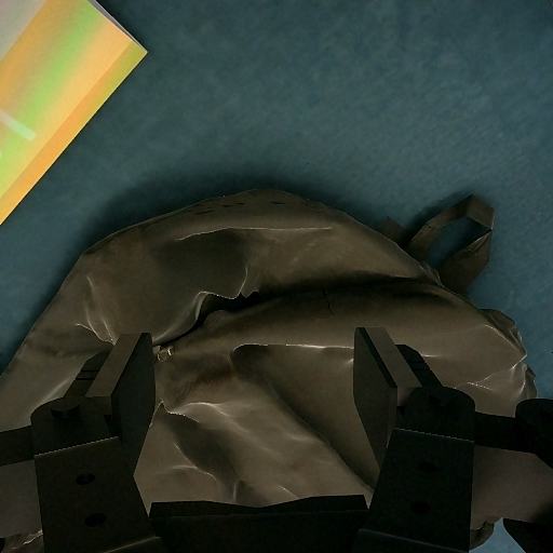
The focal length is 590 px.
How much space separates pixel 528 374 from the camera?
417mm

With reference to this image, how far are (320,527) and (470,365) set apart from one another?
31.9 cm

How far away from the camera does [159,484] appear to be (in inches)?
17.36

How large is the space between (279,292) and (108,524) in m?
0.322

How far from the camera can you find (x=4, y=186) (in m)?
0.322

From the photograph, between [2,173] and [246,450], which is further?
[246,450]

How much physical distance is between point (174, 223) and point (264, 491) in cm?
26.0

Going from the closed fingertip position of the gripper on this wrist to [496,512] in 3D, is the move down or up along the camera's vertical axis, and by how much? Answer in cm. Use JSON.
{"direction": "down", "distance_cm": 1.9}

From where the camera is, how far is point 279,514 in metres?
0.082

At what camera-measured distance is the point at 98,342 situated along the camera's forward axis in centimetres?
37.8

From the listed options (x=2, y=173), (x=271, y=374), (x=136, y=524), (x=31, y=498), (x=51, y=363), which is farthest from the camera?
(x=271, y=374)

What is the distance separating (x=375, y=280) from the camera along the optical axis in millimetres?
386

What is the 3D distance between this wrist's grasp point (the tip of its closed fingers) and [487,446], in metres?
0.064

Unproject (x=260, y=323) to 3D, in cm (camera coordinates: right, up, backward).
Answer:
(-1.0, -2.9, -36.7)

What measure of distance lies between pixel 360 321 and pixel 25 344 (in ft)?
0.666

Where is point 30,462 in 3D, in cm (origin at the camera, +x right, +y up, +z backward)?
(-4.2, -3.2, -10.1)

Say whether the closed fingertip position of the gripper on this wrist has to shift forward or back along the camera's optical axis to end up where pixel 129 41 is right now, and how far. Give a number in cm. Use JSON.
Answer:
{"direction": "forward", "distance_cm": 14.2}

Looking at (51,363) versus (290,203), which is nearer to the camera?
(290,203)

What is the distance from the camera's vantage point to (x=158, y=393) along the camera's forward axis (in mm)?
396

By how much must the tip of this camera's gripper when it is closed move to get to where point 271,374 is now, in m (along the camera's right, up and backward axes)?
(0.002, -0.041, -0.241)

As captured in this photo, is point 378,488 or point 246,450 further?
point 246,450

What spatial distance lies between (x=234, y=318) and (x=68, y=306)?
9.9 cm

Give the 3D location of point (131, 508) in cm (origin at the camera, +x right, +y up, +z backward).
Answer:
(-1.8, -2.9, -7.4)

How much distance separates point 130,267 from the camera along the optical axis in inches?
11.94

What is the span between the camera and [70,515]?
0.072 metres

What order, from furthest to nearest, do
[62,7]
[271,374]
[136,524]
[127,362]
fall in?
[271,374] > [62,7] > [127,362] > [136,524]

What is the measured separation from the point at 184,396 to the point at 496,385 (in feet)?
0.669
